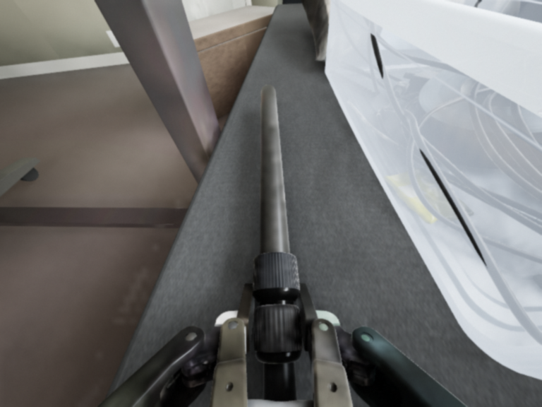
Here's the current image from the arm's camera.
Query: So how far away from us is the point at (252, 160) in this picture?
Result: 0.251 meters.
Query: Distance of the point at (233, 141) from the lens?
Result: 0.279 meters.
Query: Using depth, how far is the point at (322, 217) from the point at (233, 141)?
Result: 0.181 meters.
Query: Check whether the distance from the camera to the point at (432, 360) exceeds 0.28 meters.
Result: No.
